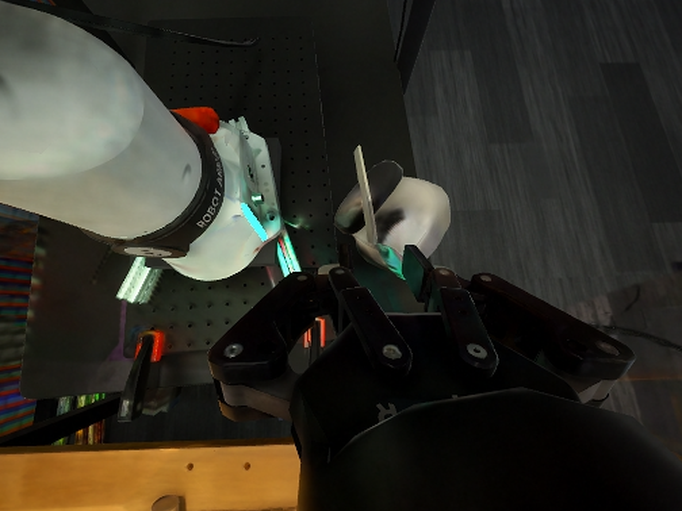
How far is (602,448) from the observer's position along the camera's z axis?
0.03 metres

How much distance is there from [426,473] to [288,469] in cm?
44.0

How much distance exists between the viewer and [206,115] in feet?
0.77

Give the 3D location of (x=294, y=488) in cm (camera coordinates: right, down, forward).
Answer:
(-6.6, 33.1, 35.8)

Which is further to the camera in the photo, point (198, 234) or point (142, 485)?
point (142, 485)

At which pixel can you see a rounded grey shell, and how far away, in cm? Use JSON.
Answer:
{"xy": [383, 221], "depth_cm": 25.9}

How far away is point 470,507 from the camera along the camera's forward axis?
29mm

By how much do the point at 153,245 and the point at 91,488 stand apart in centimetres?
41.3

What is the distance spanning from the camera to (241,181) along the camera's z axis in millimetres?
280

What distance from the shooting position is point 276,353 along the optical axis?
7.7 cm

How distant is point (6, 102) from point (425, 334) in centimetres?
19.9

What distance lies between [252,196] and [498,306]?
28.2 centimetres

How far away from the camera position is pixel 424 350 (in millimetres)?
82

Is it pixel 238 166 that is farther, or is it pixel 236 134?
pixel 236 134

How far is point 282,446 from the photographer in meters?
0.37

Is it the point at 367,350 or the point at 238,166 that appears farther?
the point at 238,166

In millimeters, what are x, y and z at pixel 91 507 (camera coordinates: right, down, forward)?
(-343, 347, 349)

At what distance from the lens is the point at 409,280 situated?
0.16 m
